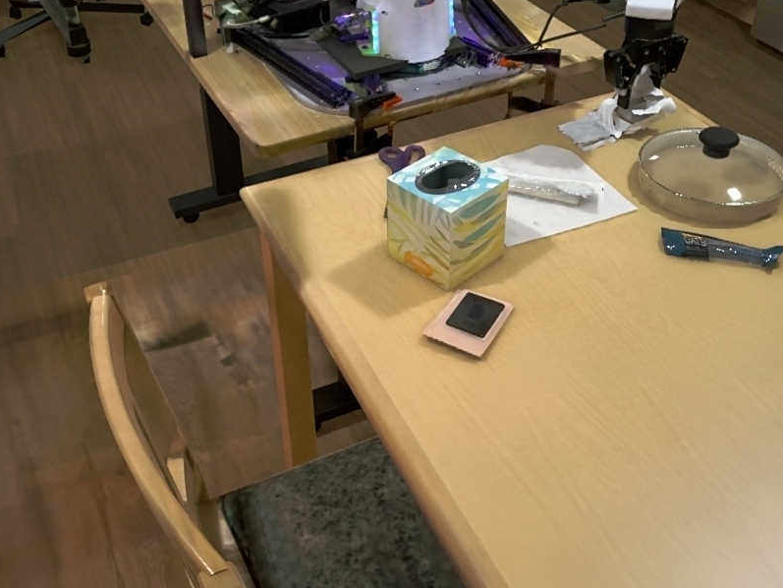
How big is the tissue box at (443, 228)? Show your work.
Physical size: about 18.6 cm
Opposite edges: (439, 286), (449, 149)
Size in the image = sqrt((449 - 439)^2 + (286 - 149)^2) = 137 px
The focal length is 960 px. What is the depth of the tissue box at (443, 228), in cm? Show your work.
Distance from the camera = focal length * physical size / size in the image = 960 * 18.6 / 137 = 130.3 cm
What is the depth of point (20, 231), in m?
2.779
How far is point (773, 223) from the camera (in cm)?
132.7
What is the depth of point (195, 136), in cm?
315.2
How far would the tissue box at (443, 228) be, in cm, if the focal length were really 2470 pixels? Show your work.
Distance from the camera = focal length * physical size / size in the image = 2470 * 18.6 / 137 = 335.3 cm
